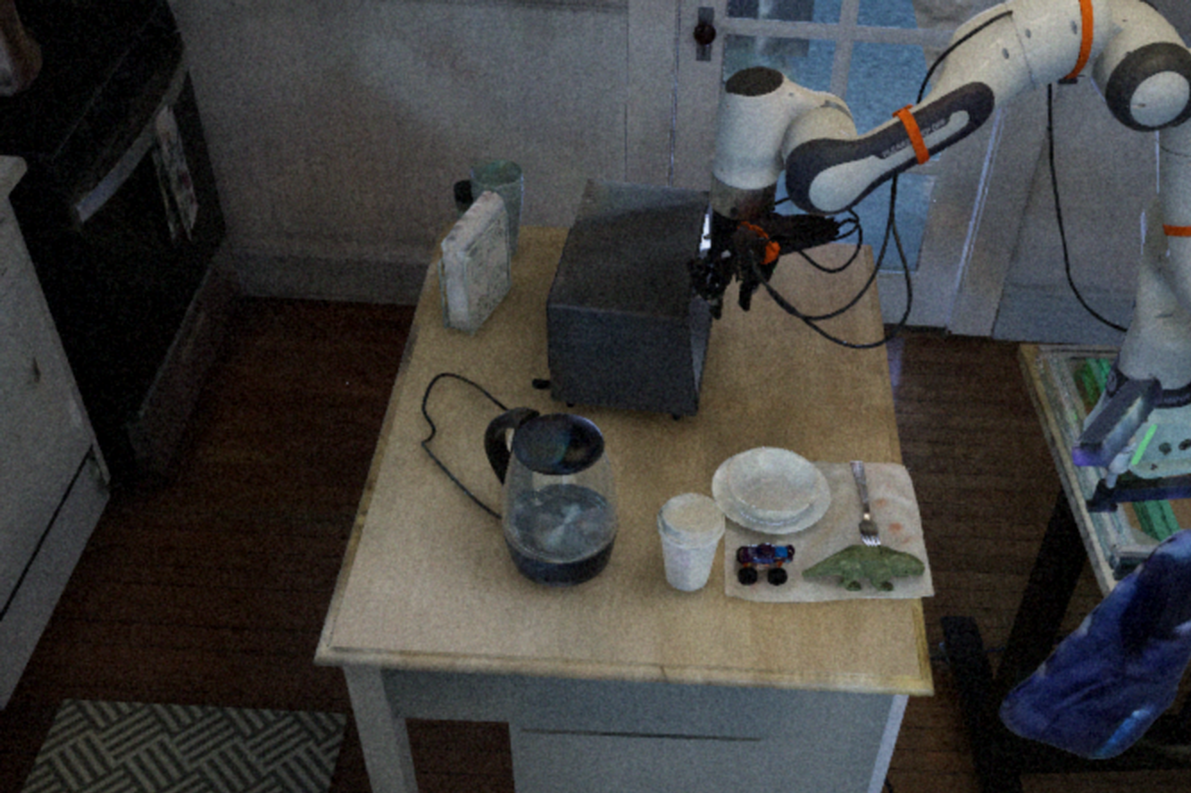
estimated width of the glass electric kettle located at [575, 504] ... 0.5 feet
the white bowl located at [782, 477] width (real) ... 0.4 feet
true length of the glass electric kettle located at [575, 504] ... 0.8 feet
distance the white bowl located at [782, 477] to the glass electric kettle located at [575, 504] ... 1.3 feet
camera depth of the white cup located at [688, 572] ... 5.6 feet
